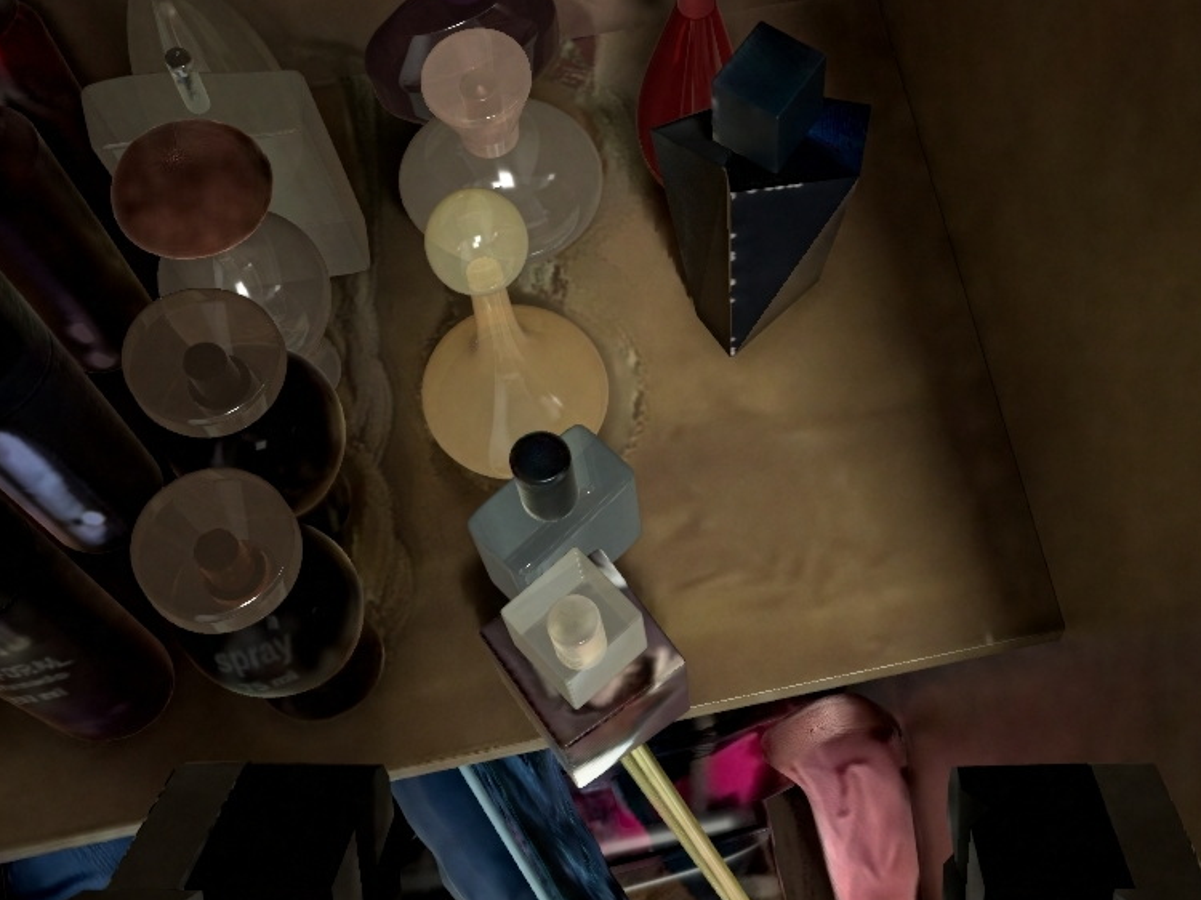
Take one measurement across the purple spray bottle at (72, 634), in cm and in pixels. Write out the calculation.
True size ≈ 4.7 cm
Opposite edges: (12, 704), (108, 594)
Apparent size = √((108 - 12)² + (704 - 594)²) = 146 px
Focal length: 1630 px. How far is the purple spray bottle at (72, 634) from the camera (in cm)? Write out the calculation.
Depth = focal length × true size / apparent size = 1630 × 4.7 / 146 = 52.5 cm
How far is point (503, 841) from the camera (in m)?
0.71
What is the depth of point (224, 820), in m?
0.11
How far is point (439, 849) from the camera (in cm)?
82.6
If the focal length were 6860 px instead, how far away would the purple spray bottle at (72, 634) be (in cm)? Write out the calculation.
Depth = focal length × true size / apparent size = 6860 × 4.7 / 146 = 220.8 cm
